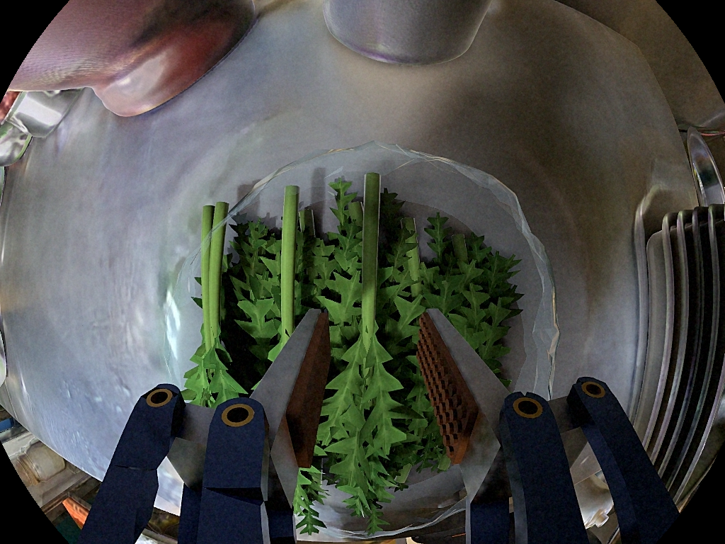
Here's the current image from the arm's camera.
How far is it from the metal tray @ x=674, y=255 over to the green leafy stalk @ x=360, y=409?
~29.0 cm
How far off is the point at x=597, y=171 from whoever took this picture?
~17.1 cm
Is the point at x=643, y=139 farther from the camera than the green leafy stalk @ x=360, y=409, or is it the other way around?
the point at x=643, y=139
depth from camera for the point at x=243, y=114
~16.9 cm
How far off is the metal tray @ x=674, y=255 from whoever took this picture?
~12.9 cm
